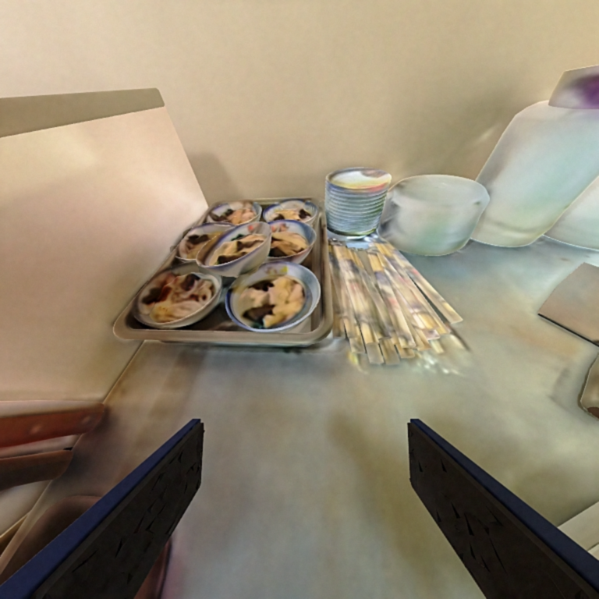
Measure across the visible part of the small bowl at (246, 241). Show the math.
Physical size ≈ 11.3 cm
Edge pixels: (196, 261), (270, 243)
Size in pixels = √((270 - 196)² + (261 - 243)²) = 76 px
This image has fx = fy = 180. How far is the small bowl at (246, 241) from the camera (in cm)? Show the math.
Distance from the camera = focal length · physical size / size in pixels = 180 · 11.3 / 76 = 26.8 cm
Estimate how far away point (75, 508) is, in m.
0.166
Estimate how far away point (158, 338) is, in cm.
21.5
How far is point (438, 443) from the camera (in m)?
0.064
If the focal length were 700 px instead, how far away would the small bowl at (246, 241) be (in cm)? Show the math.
Distance from the camera = focal length · physical size / size in pixels = 700 · 11.3 / 76 = 104.1 cm
